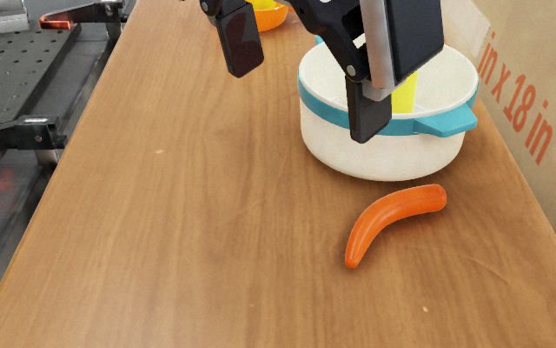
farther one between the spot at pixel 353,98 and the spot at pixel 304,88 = the spot at pixel 304,88
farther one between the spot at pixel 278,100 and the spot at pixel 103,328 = the spot at pixel 278,100
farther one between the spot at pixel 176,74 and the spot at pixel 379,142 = the spot at pixel 176,74
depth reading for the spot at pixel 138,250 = 35 cm
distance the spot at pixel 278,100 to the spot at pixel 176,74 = 10 cm
